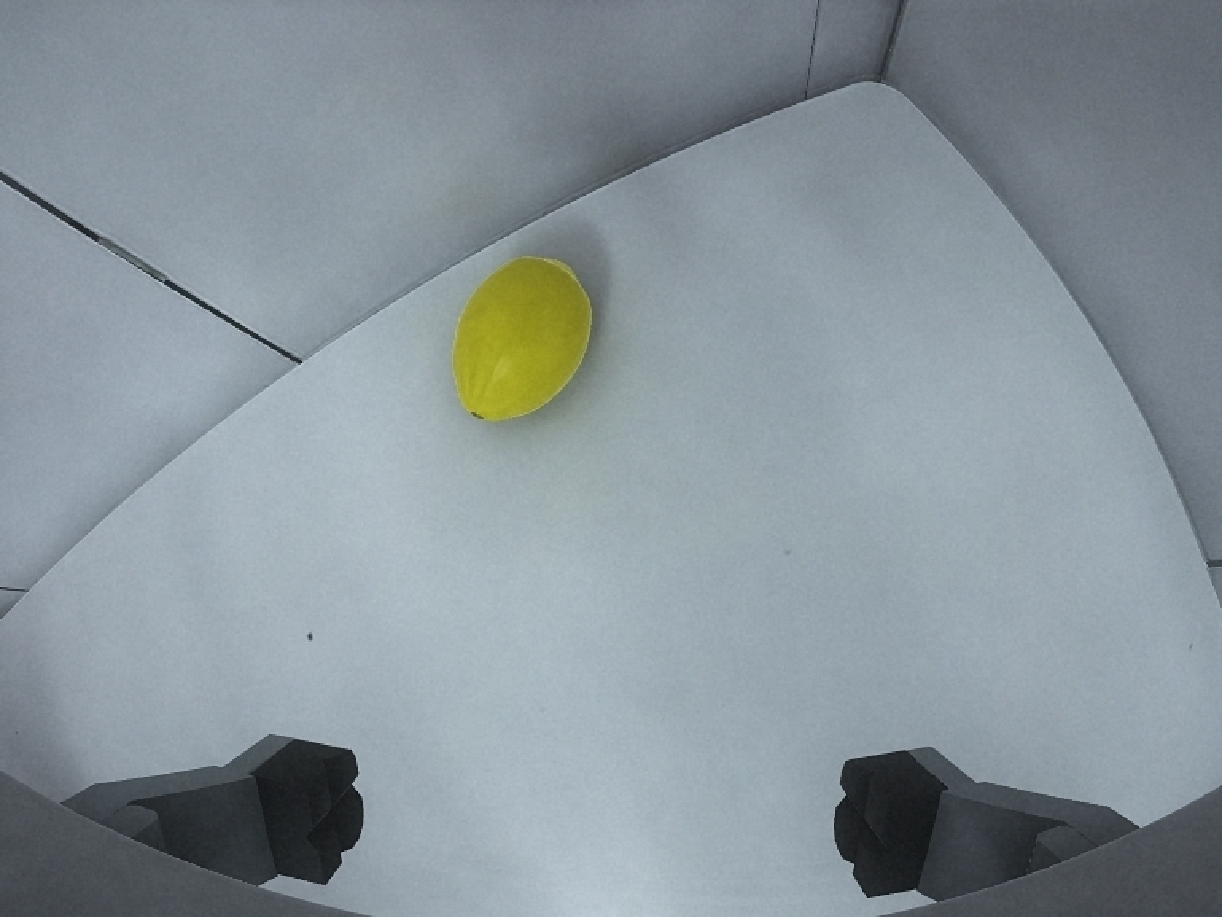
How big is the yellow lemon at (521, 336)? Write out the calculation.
True span: about 7.6 cm
Opposite edges: (510, 416), (533, 258)
Span in the image = sqrt((533 - 510)^2 + (416 - 258)^2) = 160 px
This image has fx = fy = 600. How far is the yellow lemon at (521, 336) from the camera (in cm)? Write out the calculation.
Depth = focal length * true span / span in the image = 600 * 7.6 / 160 = 28.5 cm
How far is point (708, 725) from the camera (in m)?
0.270
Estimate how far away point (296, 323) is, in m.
0.317
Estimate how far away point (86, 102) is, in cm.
13.1
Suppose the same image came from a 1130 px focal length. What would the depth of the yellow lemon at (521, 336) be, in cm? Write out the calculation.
Depth = focal length * true span / span in the image = 1130 * 7.6 / 160 = 53.7 cm
